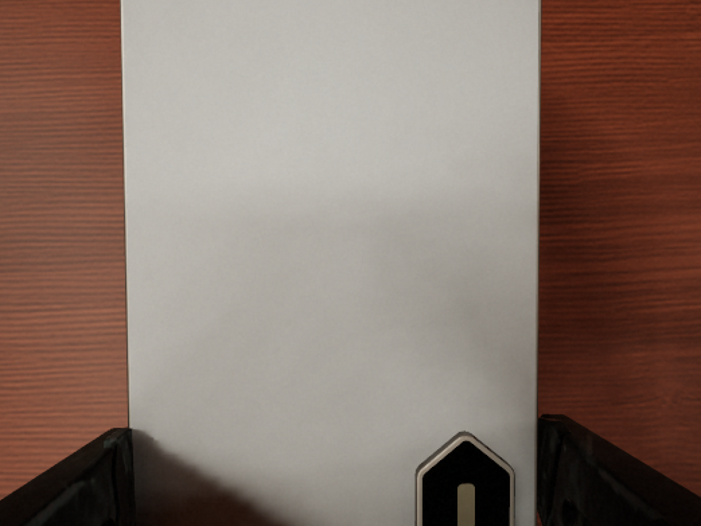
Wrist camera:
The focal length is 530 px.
[request] Is the spot at pixel [288, 412] further away from the camera than the spot at pixel [624, 427]?
A. Yes
B. No
[reply] B
[request] What is the depth value of the spot at pixel [485, 46]?
A. 15.8 centimeters
B. 8.8 centimeters
[reply] B
[request] How far away from the viewer does the spot at pixel [466, 46] sit?
A. 4.6 centimeters
B. 8.8 centimeters
[reply] B
[request] The spot at pixel [180, 487] is how far from the camera?
A. 5.1 centimeters
B. 9.2 centimeters
C. 2.8 centimeters
[reply] B
[request] What's the depth to the spot at pixel [377, 370]?
A. 1.3 centimeters
B. 4.8 centimeters
C. 2.5 centimeters
D. 9.2 centimeters
[reply] D
[request] The spot at pixel [377, 370] from the spot at pixel [180, 487], distance?
A. 2.5 centimeters
B. 1.6 centimeters
C. 3.9 centimeters
D. 6.0 centimeters
[reply] C
